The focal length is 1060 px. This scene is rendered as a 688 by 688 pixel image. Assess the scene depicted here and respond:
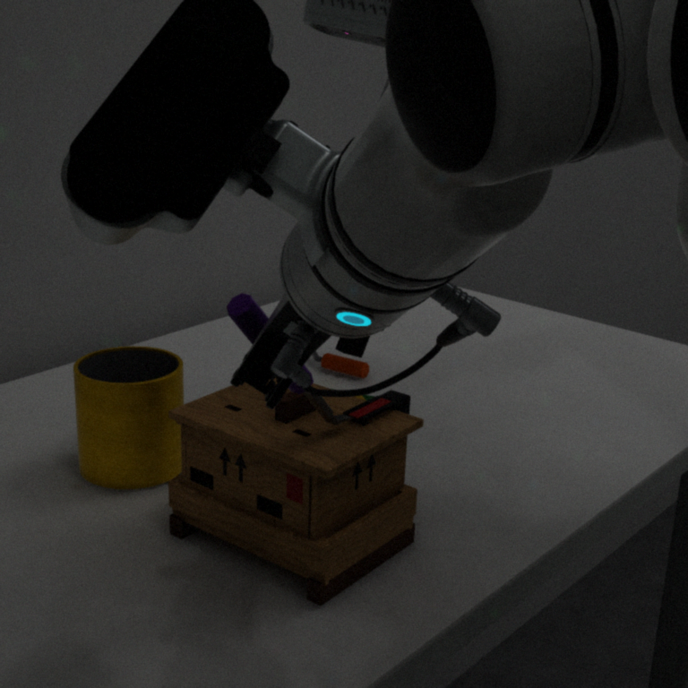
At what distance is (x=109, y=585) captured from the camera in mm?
626

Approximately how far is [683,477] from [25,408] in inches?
24.58

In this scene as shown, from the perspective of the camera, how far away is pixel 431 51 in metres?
0.235

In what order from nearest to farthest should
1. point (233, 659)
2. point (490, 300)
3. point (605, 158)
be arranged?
1. point (233, 659)
2. point (490, 300)
3. point (605, 158)

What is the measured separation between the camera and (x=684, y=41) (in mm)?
178

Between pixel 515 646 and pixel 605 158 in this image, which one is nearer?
pixel 605 158

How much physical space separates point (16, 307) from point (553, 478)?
479mm

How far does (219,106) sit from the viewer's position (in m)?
0.359

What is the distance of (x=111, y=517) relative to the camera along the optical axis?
702mm

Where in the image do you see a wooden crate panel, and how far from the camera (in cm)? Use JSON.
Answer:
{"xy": [231, 464], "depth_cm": 63.3}

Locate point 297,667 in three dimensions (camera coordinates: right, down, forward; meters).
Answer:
(-0.024, 0.171, 0.558)

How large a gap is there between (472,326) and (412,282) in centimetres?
6.5

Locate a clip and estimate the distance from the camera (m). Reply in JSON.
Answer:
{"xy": [367, 409], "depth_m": 0.651}

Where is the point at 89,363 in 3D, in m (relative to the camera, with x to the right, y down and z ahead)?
(-0.184, 0.014, 0.761)

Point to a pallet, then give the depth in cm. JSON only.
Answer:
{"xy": [350, 553], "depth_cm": 62.3}

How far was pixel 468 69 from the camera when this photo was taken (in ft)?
0.745

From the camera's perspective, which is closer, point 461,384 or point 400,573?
point 400,573

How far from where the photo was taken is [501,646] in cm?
183.0

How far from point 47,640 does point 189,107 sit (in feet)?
1.123

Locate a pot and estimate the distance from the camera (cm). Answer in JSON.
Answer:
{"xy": [110, 400], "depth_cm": 71.4}

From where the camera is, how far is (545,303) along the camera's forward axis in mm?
1658
